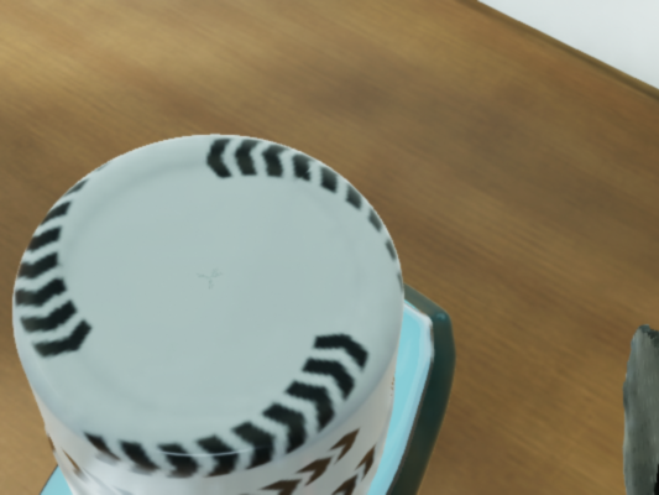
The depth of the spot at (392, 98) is 32.0 cm.
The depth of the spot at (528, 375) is 26.4 cm.
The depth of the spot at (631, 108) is 32.3 cm.
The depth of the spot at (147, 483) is 6.8 cm.
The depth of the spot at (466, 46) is 33.6 cm.
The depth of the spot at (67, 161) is 29.8 cm.
